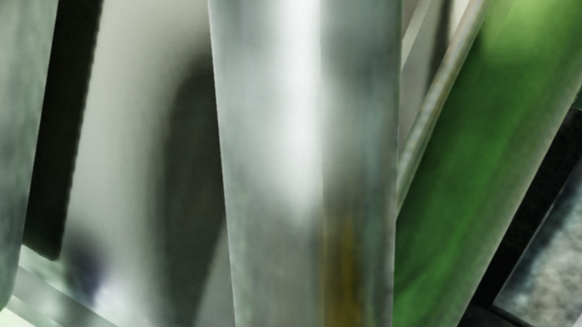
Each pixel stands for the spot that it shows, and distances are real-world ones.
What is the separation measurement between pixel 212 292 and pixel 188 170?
0.071ft

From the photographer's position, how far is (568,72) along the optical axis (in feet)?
0.373

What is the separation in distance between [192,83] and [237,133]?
40mm

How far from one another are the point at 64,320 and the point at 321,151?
0.087 meters

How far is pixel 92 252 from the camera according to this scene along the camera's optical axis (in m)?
0.127

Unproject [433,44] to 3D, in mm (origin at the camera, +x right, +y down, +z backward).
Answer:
(16, -13, -81)

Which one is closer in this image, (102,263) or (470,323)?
(102,263)

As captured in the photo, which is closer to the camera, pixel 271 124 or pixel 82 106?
pixel 271 124

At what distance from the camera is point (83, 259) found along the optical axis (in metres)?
0.129

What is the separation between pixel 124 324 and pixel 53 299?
1.5cm

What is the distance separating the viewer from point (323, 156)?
0.063 m

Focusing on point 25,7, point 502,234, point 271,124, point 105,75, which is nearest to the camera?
point 271,124

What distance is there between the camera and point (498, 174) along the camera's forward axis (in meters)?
0.120

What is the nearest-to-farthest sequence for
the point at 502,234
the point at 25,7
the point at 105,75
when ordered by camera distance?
the point at 25,7
the point at 105,75
the point at 502,234

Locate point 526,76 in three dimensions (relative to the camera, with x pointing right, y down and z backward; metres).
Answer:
(0.034, -0.013, -0.106)

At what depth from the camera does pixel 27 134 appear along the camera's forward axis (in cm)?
10.2

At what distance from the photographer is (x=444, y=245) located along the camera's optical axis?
0.406 ft

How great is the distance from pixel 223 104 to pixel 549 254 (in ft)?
1.232

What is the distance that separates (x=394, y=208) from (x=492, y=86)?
0.041 meters

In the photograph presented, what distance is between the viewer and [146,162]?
11.4 centimetres

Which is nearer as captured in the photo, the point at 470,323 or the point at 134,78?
the point at 134,78

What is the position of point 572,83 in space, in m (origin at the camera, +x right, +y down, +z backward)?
(0.046, -0.013, -0.119)

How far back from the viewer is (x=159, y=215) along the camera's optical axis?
0.385 ft
